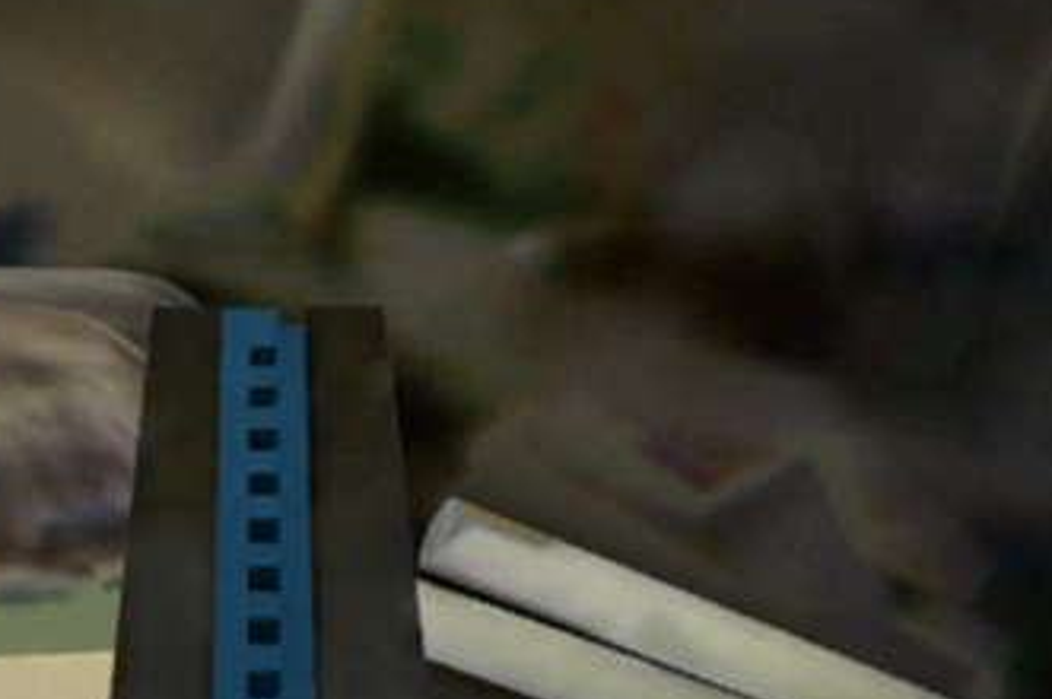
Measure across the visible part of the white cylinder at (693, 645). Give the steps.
True size ≈ 1.6 cm
Opposite edges: (684, 669), (711, 602)
Size in pixels = sqrt((711 - 684)^2 + (669 - 602)^2) = 72 px
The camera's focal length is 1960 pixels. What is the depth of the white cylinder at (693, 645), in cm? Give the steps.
Distance from the camera = focal length * true size / size in pixels = 1960 * 1.6 / 72 = 43.6 cm
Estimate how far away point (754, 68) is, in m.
0.42
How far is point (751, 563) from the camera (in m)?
0.45
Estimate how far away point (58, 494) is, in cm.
22.5
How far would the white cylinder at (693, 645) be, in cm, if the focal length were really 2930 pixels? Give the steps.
Distance from the camera = focal length * true size / size in pixels = 2930 * 1.6 / 72 = 65.1 cm
